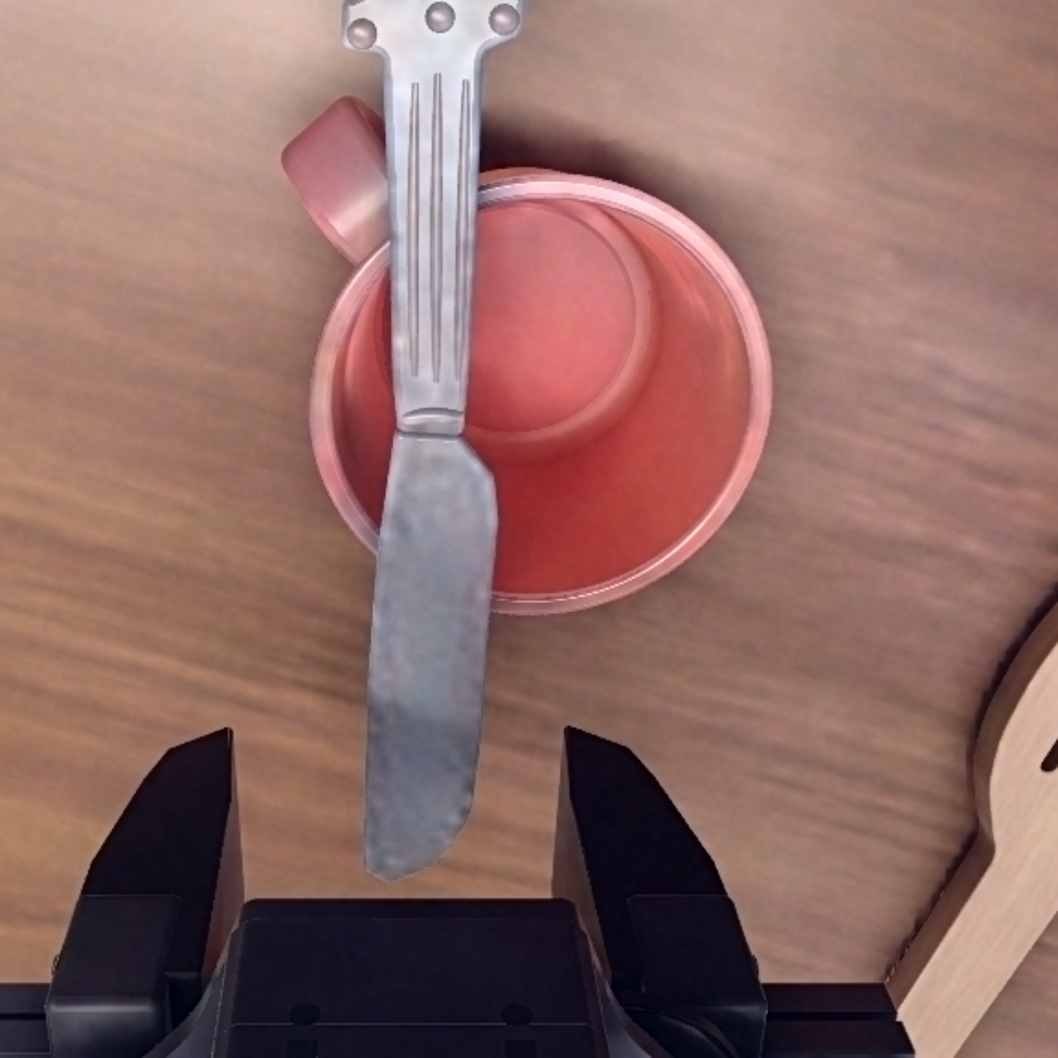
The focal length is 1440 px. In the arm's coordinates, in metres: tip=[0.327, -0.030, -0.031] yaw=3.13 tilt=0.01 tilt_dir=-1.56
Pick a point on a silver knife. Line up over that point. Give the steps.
Silver knife: at (408, 724)
Going straight down, the gripper lands at: (400, 739)
Gap right in the image: about 0.001 m
Gap up in the image: about 0.002 m
Image right, in the arm's axes = (cos(yaw), sin(yaw)) = (cos(3.13), sin(3.13)) = (-1.000, 0.012)
Image up, in the arm's axes = (-sin(yaw), cos(yaw)) = (-0.012, -1.000)
Move = gap right * image right + gap up * image up = 0.001 * (-1.000, 0.012) + 0.002 * (-0.012, -1.000) = (-0.001, -0.002) m
Target = tip + move = (0.327, -0.030) + (-0.001, -0.002) = (0.326, -0.032) m
Length of the move = sqrt((-0.001)^2 + (-0.002)^2) = 0.002 m
Lined up already (within 0.02 m)? 0.002 < 0.02, so yes
